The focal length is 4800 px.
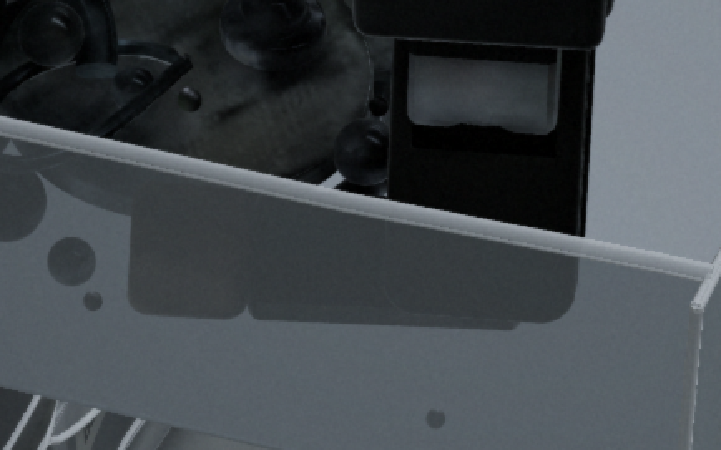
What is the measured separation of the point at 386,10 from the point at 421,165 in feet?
0.132

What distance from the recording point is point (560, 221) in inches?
21.55

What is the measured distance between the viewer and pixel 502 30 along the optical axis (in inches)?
20.09

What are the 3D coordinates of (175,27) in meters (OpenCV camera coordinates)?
(-0.023, -0.024, 0.589)

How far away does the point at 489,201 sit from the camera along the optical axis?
0.547m

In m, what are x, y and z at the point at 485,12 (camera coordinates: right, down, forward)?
(0.013, -0.022, 0.508)

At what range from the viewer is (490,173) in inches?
21.49

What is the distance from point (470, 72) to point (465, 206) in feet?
0.082

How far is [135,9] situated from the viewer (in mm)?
591

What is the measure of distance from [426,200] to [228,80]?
45 mm

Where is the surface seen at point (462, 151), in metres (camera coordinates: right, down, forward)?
(0.012, -0.008, 0.544)

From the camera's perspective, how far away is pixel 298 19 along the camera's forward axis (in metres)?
0.582

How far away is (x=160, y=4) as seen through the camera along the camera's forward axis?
1.942 ft

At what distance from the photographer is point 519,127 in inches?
20.93

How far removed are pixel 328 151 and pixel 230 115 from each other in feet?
0.043

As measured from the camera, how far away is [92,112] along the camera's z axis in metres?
0.579
